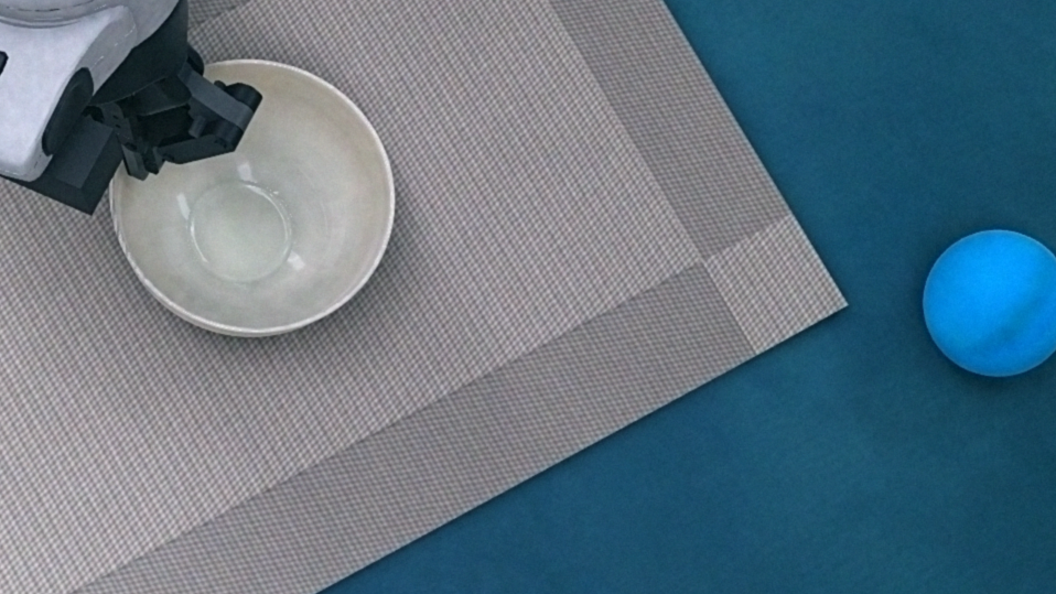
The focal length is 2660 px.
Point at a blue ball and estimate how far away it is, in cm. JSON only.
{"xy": [988, 283], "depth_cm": 114.1}
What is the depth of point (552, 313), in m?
1.170
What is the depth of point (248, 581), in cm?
111.9
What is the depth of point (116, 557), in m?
1.114
